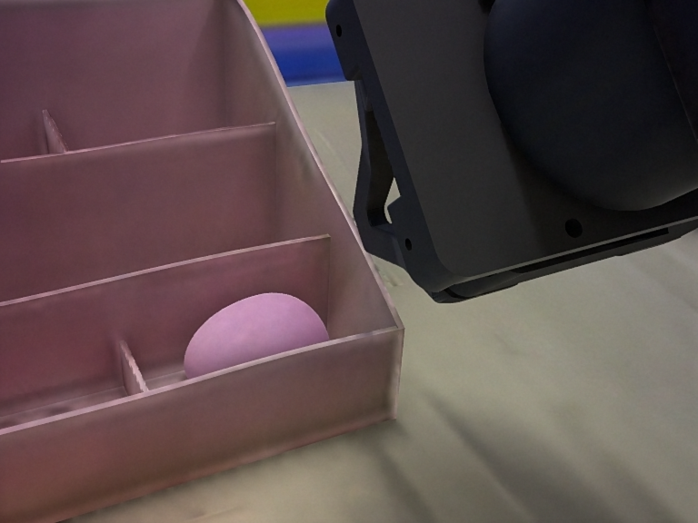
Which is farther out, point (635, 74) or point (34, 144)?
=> Point (34, 144) is the farther one.
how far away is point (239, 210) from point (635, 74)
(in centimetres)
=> Straight line: 24 cm.
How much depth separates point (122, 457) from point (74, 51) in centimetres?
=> Estimated 10 cm.
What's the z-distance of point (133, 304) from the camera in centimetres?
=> 30 cm from the camera.
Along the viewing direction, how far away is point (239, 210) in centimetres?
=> 36 cm, roughly.
